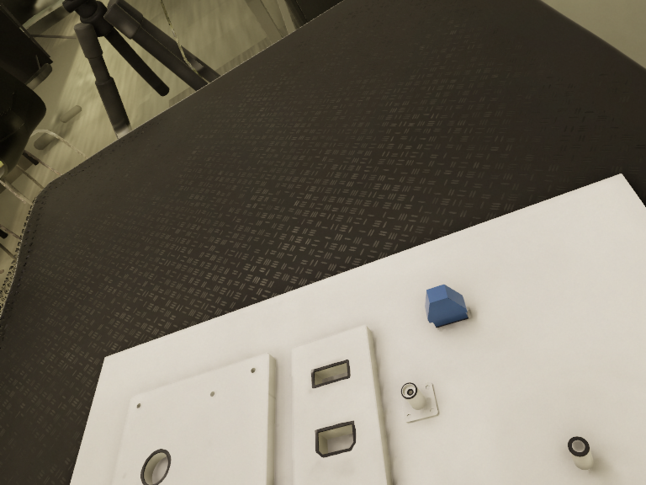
Input: I'm curious how wide the small blue block @ (443, 299) is. Answer in mm.
Output: Around 21 millimeters.
Input: The small blue block @ (443, 299) — depth? Answer in mm.
Output: Around 256 millimeters.
